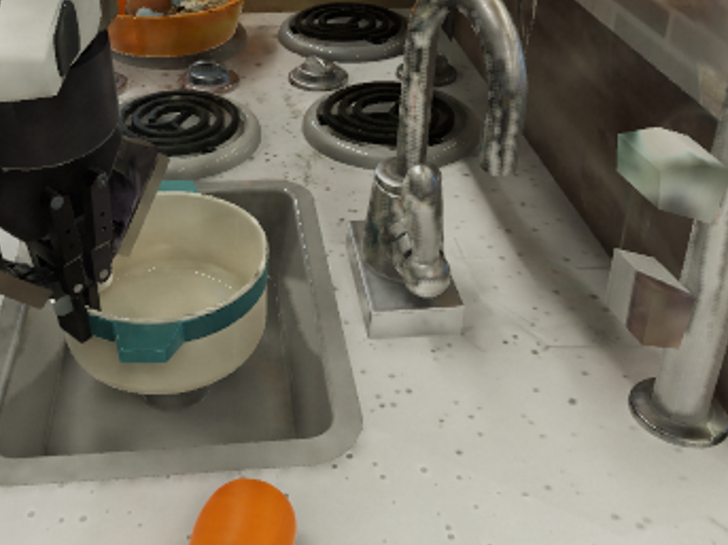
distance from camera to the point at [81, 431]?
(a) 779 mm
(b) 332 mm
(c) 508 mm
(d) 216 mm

(c)

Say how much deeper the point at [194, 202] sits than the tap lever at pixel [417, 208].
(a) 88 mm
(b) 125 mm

(b)

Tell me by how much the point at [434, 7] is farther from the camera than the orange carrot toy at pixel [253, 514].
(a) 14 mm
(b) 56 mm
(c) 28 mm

(b)

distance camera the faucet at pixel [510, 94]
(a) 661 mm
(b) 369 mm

(b)

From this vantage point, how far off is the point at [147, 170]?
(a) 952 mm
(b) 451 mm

(b)

